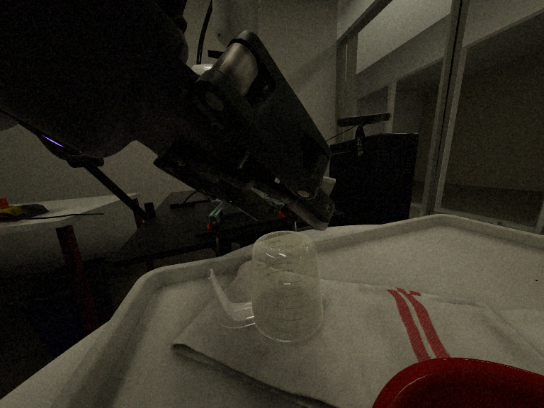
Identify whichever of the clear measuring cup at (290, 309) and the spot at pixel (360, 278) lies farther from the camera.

The spot at pixel (360, 278).

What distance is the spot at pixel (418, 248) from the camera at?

336 mm.

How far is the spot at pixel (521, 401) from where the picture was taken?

94 mm.

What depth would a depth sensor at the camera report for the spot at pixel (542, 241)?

302 mm.

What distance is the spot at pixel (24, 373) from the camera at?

858 mm.

